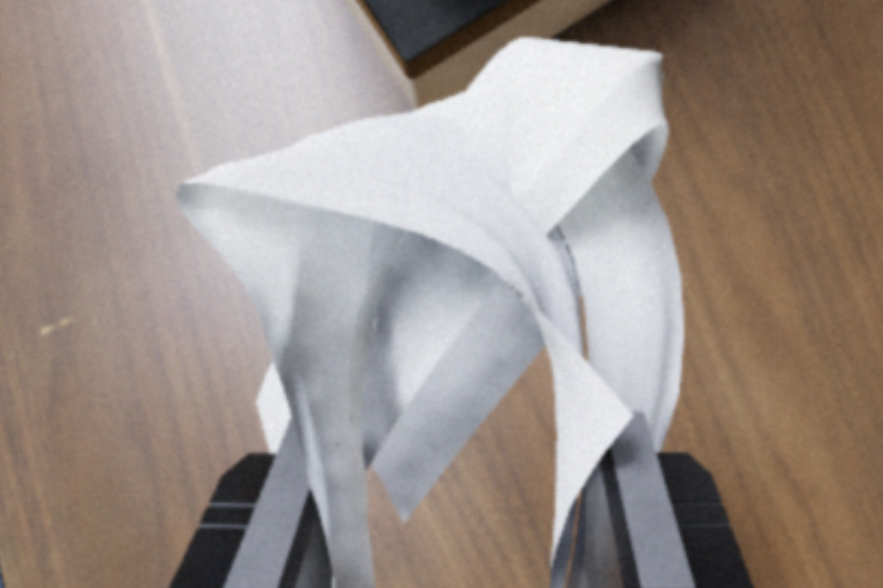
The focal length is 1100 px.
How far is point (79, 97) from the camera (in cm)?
42.8
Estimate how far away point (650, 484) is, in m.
0.119
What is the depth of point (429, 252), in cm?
14.4
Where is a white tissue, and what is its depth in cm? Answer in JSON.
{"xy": [449, 313], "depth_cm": 14.0}
